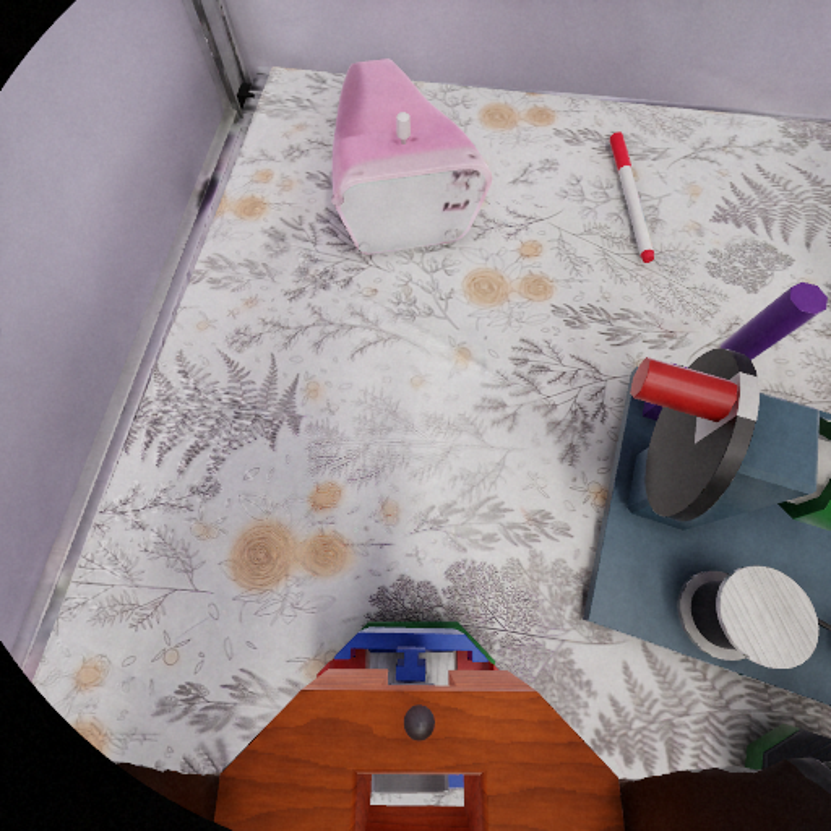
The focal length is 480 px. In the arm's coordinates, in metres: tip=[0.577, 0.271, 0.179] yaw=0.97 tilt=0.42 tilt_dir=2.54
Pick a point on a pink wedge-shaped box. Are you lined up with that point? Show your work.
Pink wedge-shaped box: at (390, 133)
Spot straight below the gripper: (417, 680)
Gap right in the image ≈ -0.018 m
Gap up in the image ≈ 0.354 m
Image right, in the arm's axes = (cos(yaw), sin(yaw)) = (cos(0.97), sin(0.97)) = (0.565, 0.825)
Image up, in the arm's axes = (-sin(yaw), cos(yaw)) = (-0.825, 0.565)
Move = gap right × image right + gap up × image up = -0.018 × (0.565, 0.825) + 0.354 × (-0.825, 0.565) = (-0.302, 0.185) m
Target = tip + move = (0.577, 0.271) + (-0.302, 0.185) = (0.275, 0.456) m
Length of the move = √((-0.302)² + 0.185²) = 0.354 m
Lined up (within 0.02 m)? 0.354 ≥ 0.02, so no
